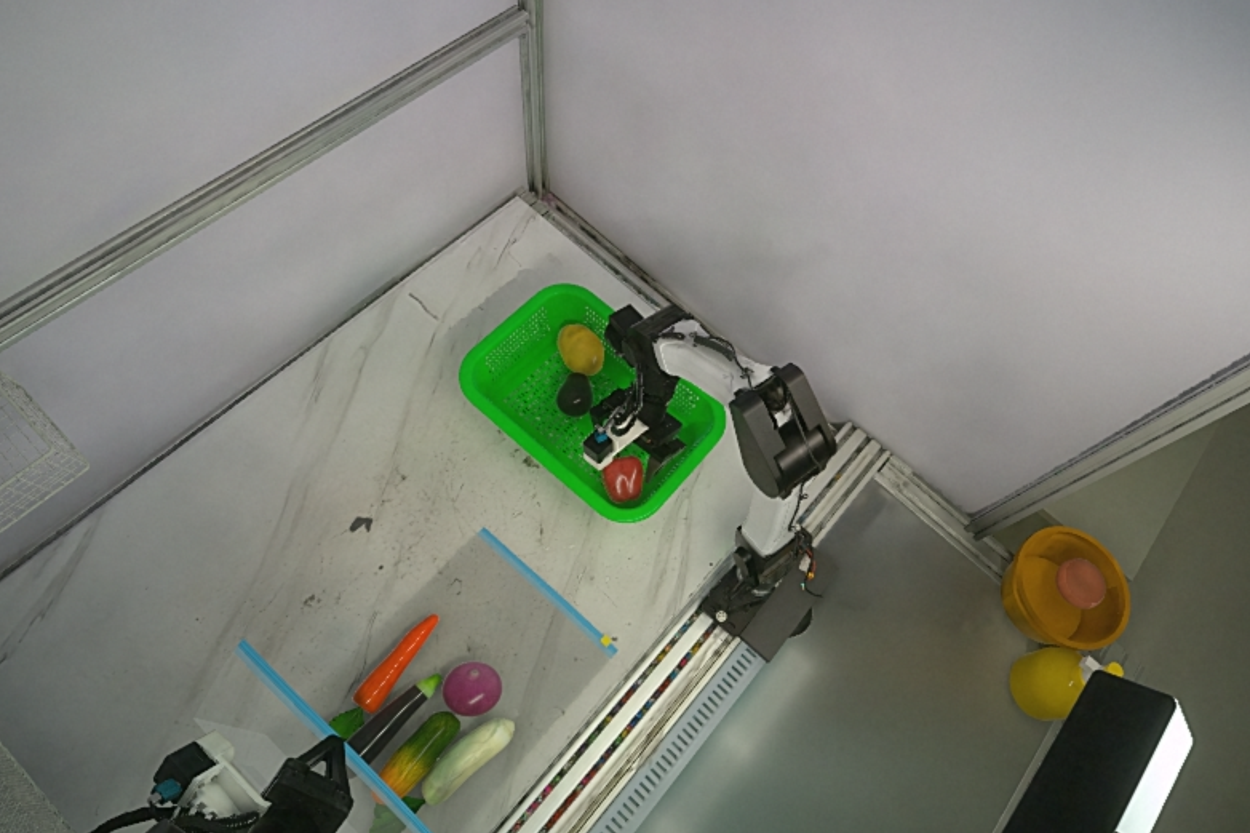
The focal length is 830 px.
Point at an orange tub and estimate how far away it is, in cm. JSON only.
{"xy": [1058, 581], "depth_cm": 123.1}
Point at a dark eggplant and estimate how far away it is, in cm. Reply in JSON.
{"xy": [378, 726], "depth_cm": 105.8}
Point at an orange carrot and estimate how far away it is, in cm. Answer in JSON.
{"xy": [398, 659], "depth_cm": 110.7}
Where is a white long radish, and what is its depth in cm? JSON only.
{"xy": [459, 771], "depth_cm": 104.6}
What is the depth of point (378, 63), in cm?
105.7
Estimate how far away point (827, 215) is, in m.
1.089
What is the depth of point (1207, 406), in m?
0.884
